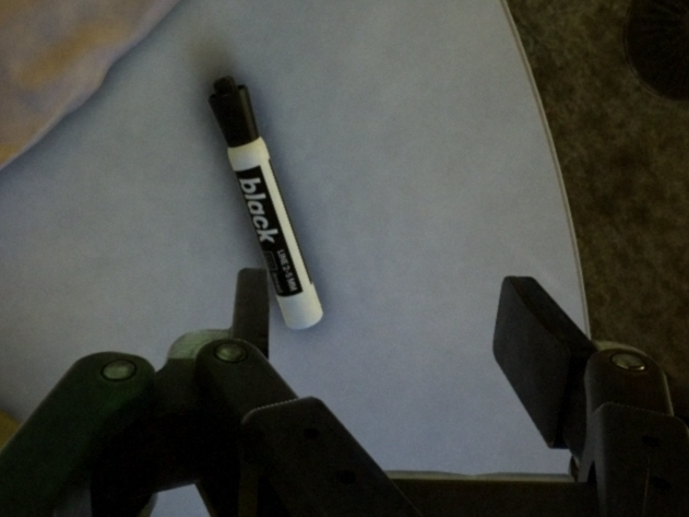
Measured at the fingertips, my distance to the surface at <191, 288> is 184mm.
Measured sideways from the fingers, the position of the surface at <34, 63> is 121mm to the left.
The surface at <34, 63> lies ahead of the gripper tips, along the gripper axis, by 142mm.
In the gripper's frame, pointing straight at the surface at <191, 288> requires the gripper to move down.
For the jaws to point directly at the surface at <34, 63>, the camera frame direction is up.
